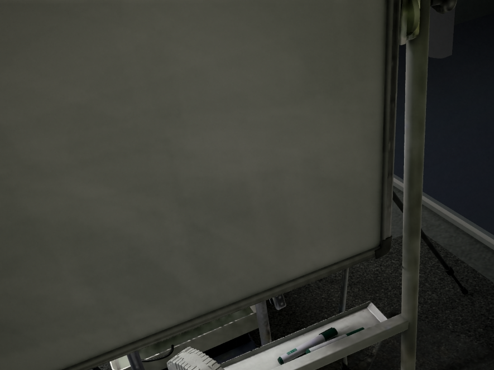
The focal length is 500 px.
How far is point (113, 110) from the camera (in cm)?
63.9
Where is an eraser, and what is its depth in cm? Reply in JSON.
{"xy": [200, 368], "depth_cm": 98.6}
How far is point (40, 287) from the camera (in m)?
0.736
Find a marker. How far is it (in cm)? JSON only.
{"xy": [288, 356], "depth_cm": 103.9}
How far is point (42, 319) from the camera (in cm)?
76.6
